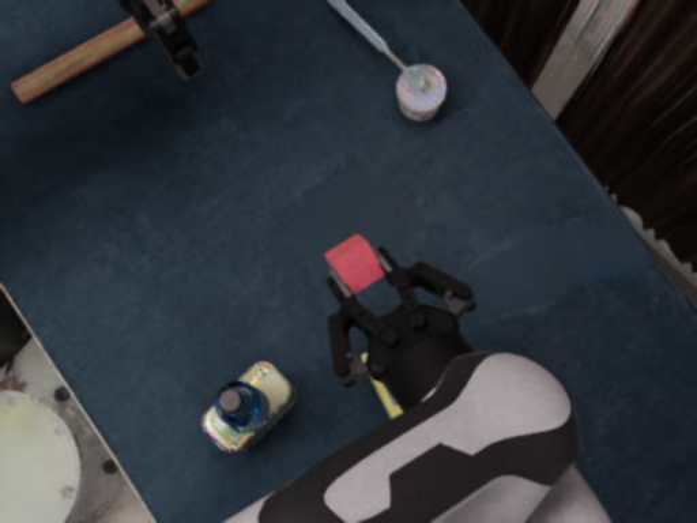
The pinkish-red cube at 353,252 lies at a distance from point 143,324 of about 1 foot.
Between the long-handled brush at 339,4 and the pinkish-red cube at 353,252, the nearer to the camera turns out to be the pinkish-red cube.
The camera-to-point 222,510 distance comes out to 4 feet.
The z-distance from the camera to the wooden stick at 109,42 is 4 feet.
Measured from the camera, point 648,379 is 4 feet away.
